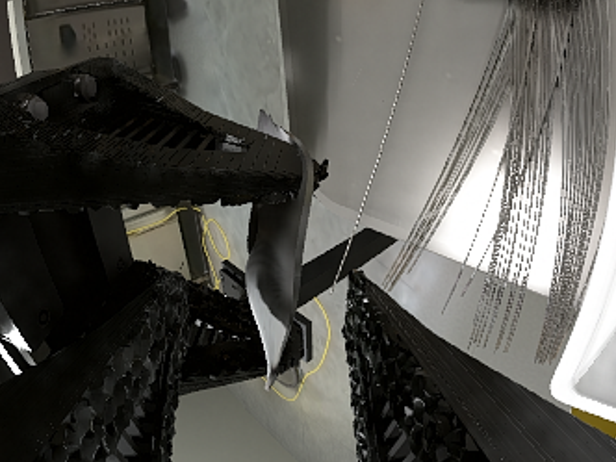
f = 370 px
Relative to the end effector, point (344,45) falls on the right.
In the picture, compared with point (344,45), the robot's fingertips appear lower.
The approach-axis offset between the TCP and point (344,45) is 9.3 in.
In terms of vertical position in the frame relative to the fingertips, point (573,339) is further down.
